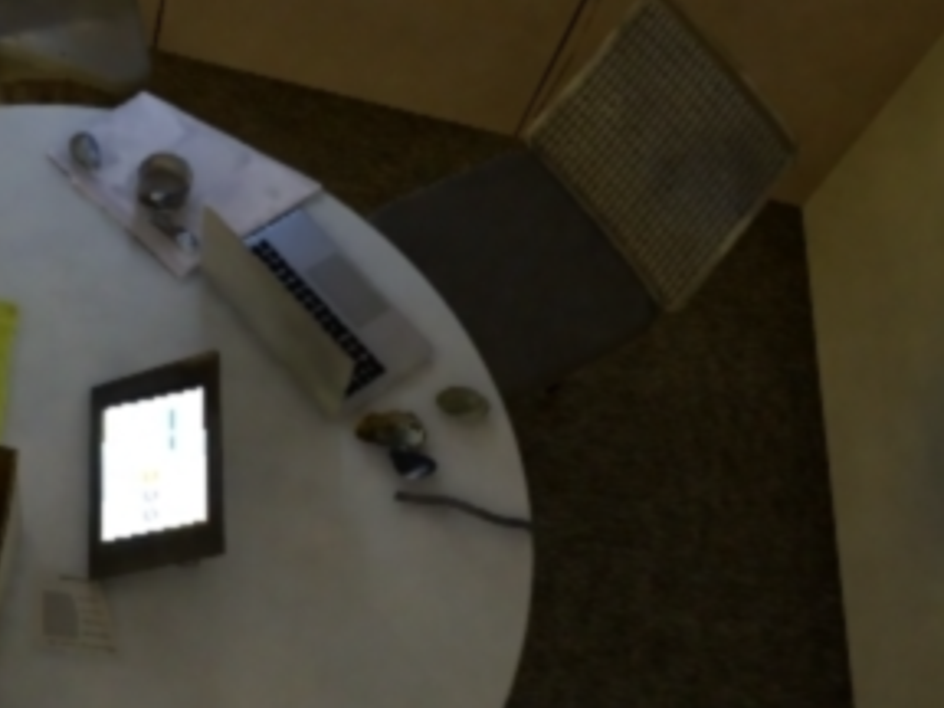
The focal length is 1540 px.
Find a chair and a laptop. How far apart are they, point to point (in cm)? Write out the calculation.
Chair: at (562, 273), depth ≈ 289.6 cm
Laptop: at (299, 319), depth ≈ 221.4 cm
Difference across the image ≈ 51.0 cm
Depth difference = 289.6 - 221.4 = 68.2 cm
Distance = √(difference across the image² + depth difference²) = √(51.0² + 68.2²) = 85.2 cm
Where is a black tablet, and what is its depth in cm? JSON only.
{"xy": [136, 463], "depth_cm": 217.9}
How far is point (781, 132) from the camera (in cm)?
259.5
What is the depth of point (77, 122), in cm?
254.2
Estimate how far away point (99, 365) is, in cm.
230.9
